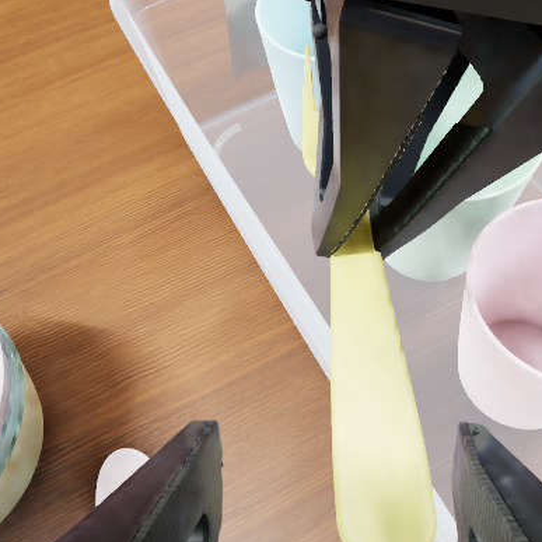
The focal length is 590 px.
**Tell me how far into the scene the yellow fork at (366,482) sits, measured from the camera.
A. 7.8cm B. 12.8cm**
B

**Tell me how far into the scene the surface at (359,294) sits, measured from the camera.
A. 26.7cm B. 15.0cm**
B

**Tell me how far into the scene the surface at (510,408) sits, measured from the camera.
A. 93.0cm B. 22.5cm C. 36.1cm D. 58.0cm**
B

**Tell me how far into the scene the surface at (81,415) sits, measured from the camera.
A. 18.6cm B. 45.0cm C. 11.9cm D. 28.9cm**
D

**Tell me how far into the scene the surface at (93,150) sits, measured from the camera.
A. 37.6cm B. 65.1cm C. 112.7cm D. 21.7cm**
A

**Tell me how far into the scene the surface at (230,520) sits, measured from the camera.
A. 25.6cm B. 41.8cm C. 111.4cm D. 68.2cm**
A

